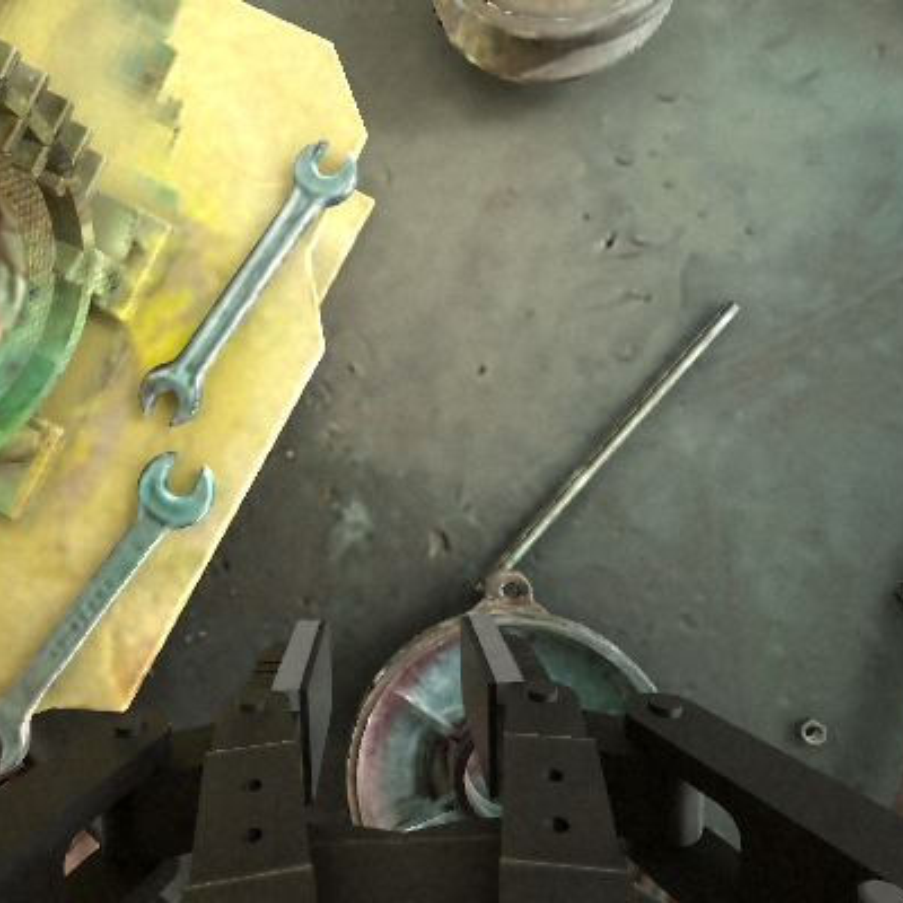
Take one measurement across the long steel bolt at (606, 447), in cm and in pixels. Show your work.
Actual span ≈ 13.6 cm
Edge pixels: (478, 591), (735, 303)
Apparent span = √((735 - 478)² + (591 - 303)²) = 386 px
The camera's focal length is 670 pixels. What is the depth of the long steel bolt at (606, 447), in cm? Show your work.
Distance from the camera = focal length × actual span / apparent span = 670 × 13.6 / 386 = 23.6 cm
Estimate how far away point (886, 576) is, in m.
0.230
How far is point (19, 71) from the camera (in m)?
0.150
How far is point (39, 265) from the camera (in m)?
0.183
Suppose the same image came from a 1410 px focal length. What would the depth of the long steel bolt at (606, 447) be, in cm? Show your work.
Distance from the camera = focal length × actual span / apparent span = 1410 × 13.6 / 386 = 49.7 cm
